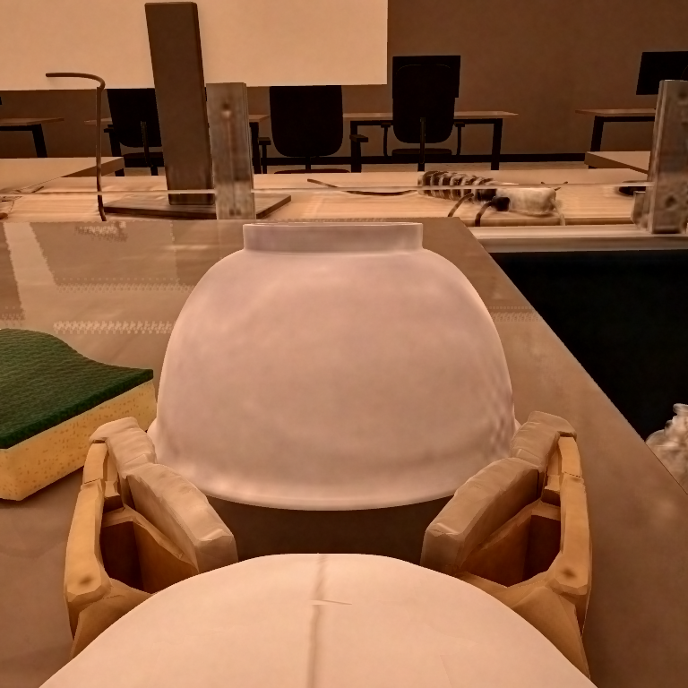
closest to lens, the surface at x=505, y=627 or the surface at x=116, y=331 ... the surface at x=505, y=627
further back: the surface at x=503, y=411 or the white bowl at x=349, y=380 ... the surface at x=503, y=411
closer: the surface at x=421, y=655 or the surface at x=480, y=245 ... the surface at x=421, y=655
sensor-to-surface at x=382, y=374 distance ... 16 centimetres
the surface at x=328, y=317 observed depth ... 16 centimetres
